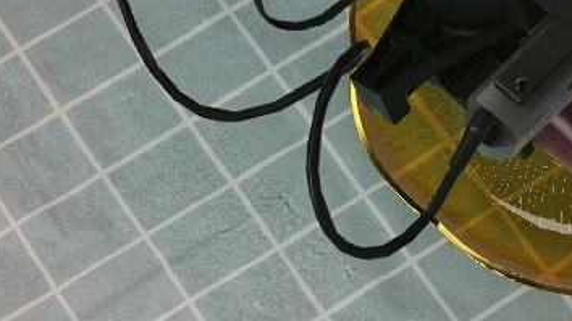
Operator: Is the spot at (524, 318) less than 200 centimetres out from the lens?
Robot: Yep.
Operator: Is distance camera to the spot at (461, 79) smaller than 180 centimetres?
Robot: Yep.
Operator: distance camera the spot at (176, 31)
Robot: About 101.8 centimetres.
